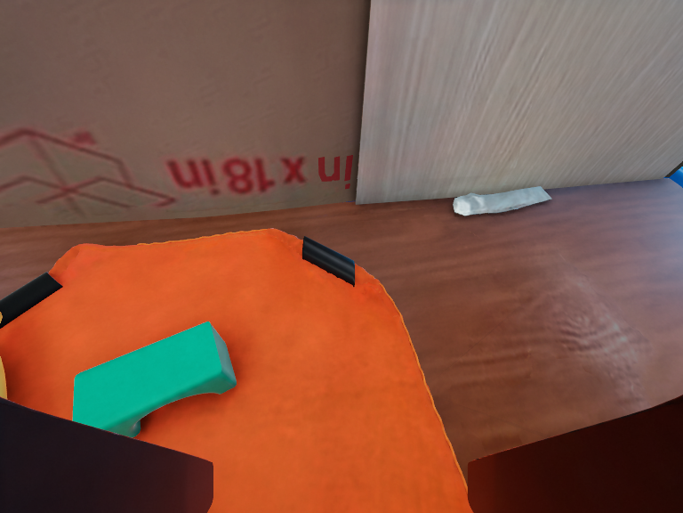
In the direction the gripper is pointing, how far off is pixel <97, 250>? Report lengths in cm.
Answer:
13.2 cm.
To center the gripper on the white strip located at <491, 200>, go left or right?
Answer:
Right.
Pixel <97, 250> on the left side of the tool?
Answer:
Yep.
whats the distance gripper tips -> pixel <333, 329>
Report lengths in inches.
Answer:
4.1 in.
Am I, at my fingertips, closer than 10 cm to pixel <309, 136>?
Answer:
Nope.
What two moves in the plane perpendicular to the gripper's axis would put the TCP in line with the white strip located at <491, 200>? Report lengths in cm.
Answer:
Right by 15.1 cm; up by 12.2 cm.
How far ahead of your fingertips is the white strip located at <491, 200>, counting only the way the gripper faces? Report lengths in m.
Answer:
0.192 m.
